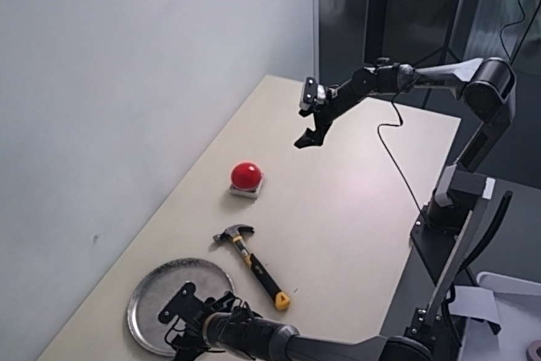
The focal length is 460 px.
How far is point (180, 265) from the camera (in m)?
1.19
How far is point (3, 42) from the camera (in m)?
0.76
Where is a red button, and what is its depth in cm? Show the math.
Location: (242, 184)
Edges: (244, 196), (250, 162)
Apparent span = √((250 − 244)² + (196 − 162)²) = 35 px
True span ≈ 9.9 cm
Depth = focal length × true span / apparent span = 460 × 9.9 / 35 = 130.1 cm
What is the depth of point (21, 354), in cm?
101.2
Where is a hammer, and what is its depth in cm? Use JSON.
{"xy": [233, 236], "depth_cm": 121.3}
